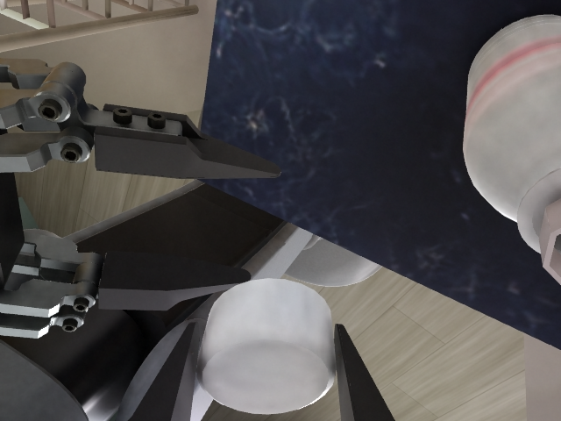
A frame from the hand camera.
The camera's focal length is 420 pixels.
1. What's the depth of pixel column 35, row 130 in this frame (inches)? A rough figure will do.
Approximately 5 inches.
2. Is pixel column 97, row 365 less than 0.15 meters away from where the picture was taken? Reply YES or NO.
NO.
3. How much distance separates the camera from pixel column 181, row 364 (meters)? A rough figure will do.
Approximately 0.09 meters.
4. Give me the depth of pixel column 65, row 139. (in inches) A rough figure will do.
Approximately 5 inches.
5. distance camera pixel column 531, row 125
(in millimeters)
Approximately 137 millimeters.
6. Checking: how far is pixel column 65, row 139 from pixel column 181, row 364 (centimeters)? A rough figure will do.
Approximately 7 centimeters.
